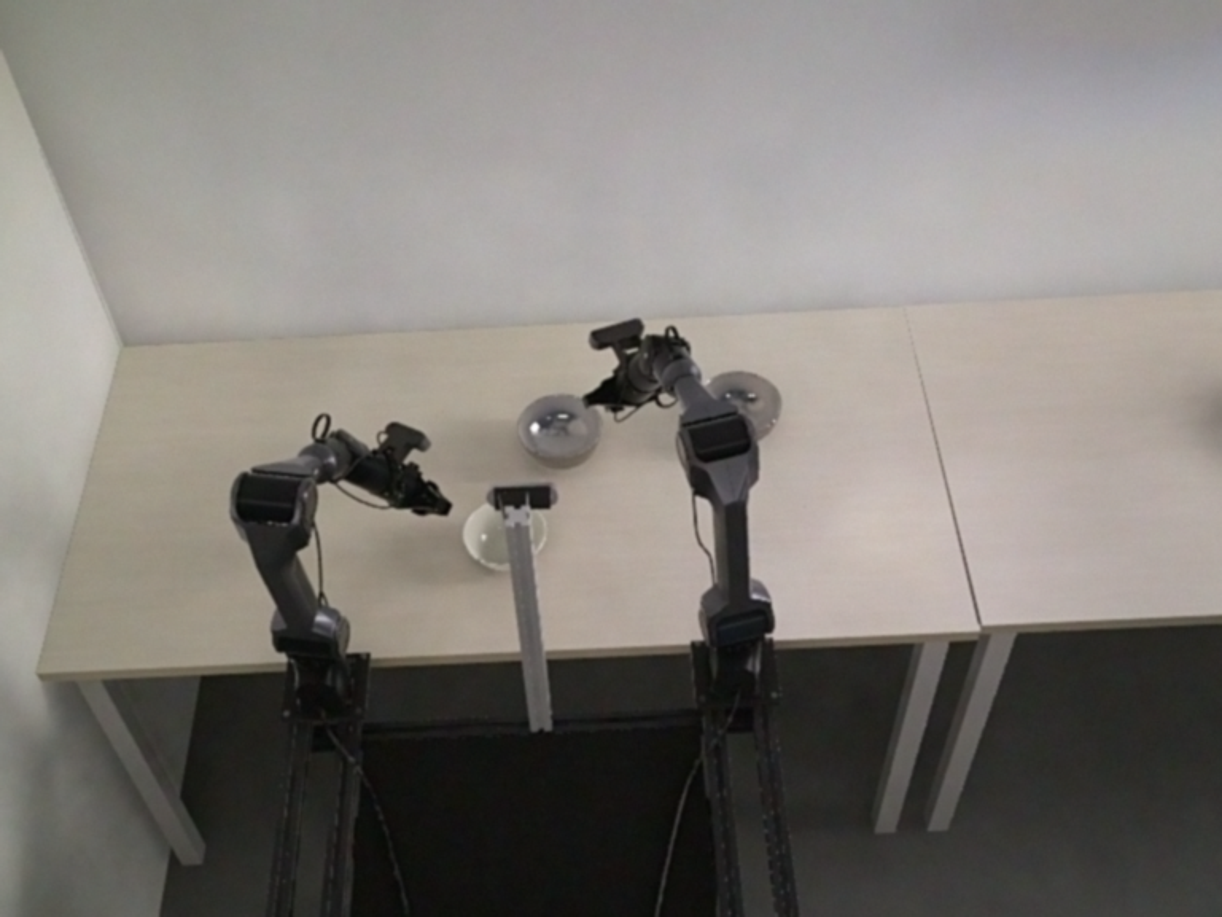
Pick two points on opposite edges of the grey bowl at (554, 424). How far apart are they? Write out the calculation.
Real size ≈ 13.9 cm
Opposite edges: (517, 433), (601, 433)
Apparent size = 601 − 517 = 84 px
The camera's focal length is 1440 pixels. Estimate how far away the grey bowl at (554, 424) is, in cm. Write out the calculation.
Distance = focal length × real size ÷ apparent size = 1440 × 13.9 ÷ 84 = 238.3 cm
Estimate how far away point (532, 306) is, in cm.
260.6
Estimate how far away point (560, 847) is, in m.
1.98
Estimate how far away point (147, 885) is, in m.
2.65
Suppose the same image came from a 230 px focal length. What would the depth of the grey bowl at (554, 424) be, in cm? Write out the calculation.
Distance = focal length × real size ÷ apparent size = 230 × 13.9 ÷ 84 = 38.1 cm
